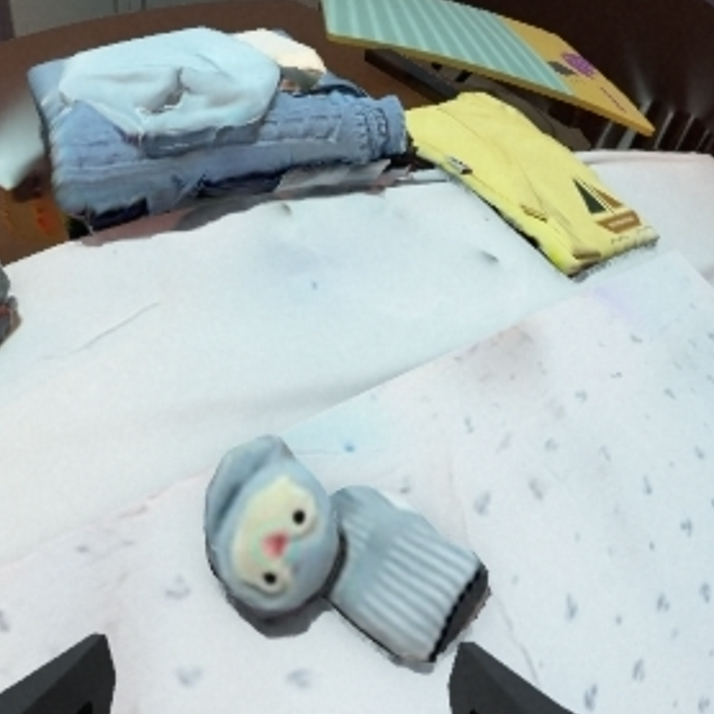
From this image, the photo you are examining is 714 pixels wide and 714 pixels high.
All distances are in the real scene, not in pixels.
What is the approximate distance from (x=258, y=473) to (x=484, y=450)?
10.9 centimetres

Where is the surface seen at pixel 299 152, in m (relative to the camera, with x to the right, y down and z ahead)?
(-0.030, -0.119, 0.295)

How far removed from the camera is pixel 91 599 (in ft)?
0.51

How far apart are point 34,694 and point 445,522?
171mm

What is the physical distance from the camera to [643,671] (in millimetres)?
182

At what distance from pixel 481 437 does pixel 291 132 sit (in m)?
0.19

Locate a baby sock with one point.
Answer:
[273,527]

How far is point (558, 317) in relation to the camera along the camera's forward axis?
0.30 m

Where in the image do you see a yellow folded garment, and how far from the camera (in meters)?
[576, 214], 0.367 meters

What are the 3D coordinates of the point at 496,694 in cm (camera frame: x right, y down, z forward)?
(2.6, 5.5, 7.6)

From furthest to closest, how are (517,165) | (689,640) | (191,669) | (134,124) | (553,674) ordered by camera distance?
(517,165) → (134,124) → (689,640) → (553,674) → (191,669)

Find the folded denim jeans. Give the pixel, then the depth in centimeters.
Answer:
(286,142), 28.8 centimeters

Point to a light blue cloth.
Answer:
(155, 70)

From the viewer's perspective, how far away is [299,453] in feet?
0.69

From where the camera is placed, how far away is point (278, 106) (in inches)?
11.17

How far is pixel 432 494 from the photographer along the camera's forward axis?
21.2cm

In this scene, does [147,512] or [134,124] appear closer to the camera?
[147,512]

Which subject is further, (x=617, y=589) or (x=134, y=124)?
(x=134, y=124)

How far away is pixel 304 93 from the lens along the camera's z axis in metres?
0.35

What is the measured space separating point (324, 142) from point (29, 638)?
0.29 metres

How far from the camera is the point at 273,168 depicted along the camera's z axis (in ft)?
0.98
